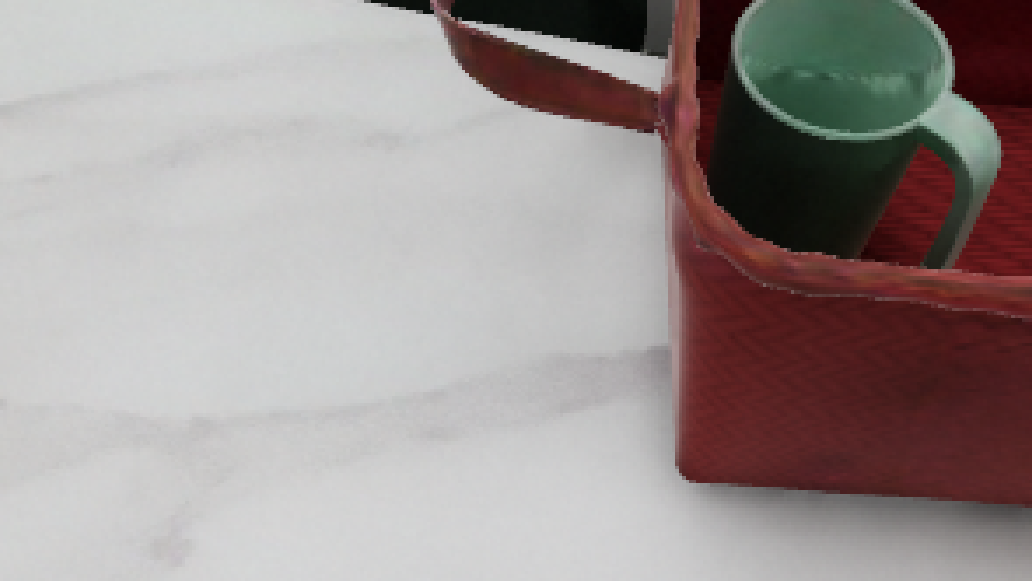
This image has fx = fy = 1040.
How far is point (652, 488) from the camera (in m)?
0.45
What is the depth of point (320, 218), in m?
0.52
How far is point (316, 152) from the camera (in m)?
0.54
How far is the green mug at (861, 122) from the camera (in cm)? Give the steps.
Actual size ~ 10.6 cm
Endpoints: (721, 97), (1000, 147)
Size in pixels = sqrt((1000 - 721)**2 + (147 - 97)**2) = 283 px
Depth = focal length * actual size / size in pixels = 1040 * 10.6 / 283 = 39.0 cm
